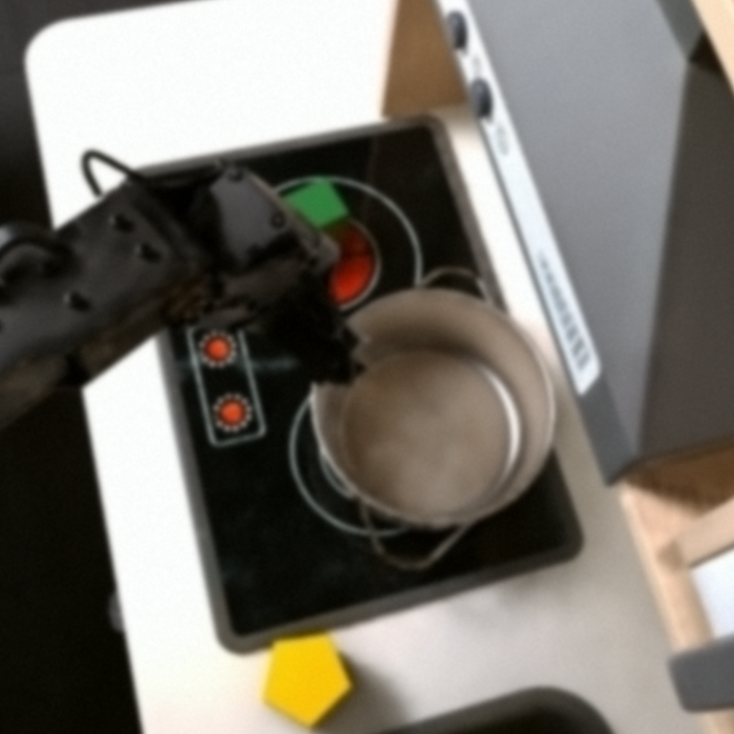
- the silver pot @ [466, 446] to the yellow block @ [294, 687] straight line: 15.4 centimeters
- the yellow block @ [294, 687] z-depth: 49.3 centimeters
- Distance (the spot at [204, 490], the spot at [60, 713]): 59.5 centimeters
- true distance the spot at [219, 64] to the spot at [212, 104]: 2.9 centimeters
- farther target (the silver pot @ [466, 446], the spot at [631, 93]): The silver pot @ [466, 446]
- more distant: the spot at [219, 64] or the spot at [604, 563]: The spot at [219, 64]
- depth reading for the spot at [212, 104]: 63.9 centimeters
